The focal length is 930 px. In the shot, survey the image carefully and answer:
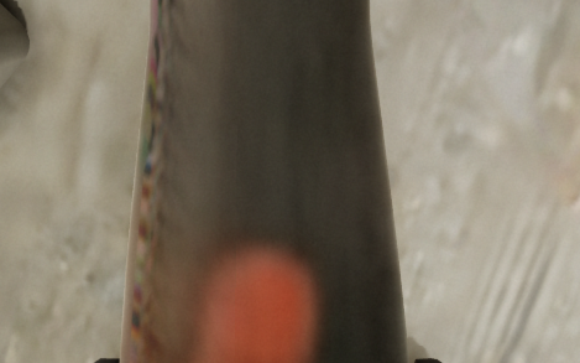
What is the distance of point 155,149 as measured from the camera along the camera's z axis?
0.303ft

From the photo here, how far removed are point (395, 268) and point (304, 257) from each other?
14mm

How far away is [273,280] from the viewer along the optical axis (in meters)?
0.088

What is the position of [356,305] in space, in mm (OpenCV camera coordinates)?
(7, 12, 92)

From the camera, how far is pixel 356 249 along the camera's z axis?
9.1 centimetres

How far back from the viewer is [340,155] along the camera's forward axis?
0.090 meters

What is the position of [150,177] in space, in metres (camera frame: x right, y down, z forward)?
(-0.014, 0.000, 0.093)

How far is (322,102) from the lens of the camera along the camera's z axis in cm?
8.9

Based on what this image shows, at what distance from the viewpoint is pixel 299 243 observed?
0.290 feet

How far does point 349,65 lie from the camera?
9.1 centimetres

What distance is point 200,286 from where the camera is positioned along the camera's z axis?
3.52 inches

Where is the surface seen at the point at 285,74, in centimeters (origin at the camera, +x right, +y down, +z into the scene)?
(0.0, -1.0, 8.7)

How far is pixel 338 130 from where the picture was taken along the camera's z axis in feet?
0.294
